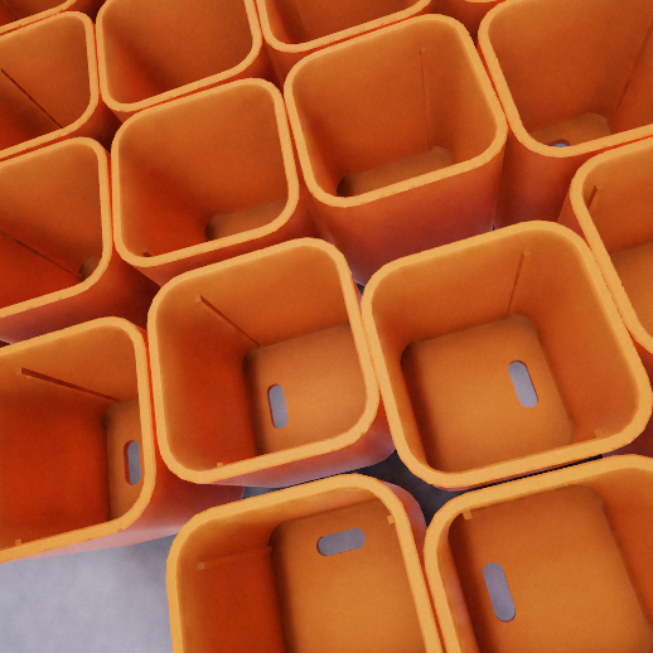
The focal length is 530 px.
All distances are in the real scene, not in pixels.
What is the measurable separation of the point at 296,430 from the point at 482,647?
0.048 meters

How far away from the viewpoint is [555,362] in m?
0.094

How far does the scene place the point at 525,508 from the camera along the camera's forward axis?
0.297 feet

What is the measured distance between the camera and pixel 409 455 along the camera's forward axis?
0.066m

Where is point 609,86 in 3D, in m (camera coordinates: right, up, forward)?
(0.056, 0.048, 0.102)

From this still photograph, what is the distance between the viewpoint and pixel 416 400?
0.330 feet

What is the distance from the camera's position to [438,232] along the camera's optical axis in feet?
0.302

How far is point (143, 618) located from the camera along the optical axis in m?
0.101

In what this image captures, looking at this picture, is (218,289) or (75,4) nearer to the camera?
(218,289)

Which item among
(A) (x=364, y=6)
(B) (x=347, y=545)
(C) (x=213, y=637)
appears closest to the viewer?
(C) (x=213, y=637)

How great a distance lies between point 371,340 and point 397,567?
0.046 m

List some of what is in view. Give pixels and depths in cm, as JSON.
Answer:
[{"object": "housing", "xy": [19, 406], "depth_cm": 9.3}]

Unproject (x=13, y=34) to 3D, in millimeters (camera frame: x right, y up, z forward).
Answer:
(-64, 60, 110)

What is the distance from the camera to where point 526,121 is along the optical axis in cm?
11.0

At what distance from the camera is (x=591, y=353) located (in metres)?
0.074

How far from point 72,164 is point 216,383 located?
50 mm

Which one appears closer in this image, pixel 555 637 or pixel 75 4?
pixel 555 637

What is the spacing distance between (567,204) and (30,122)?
0.398ft
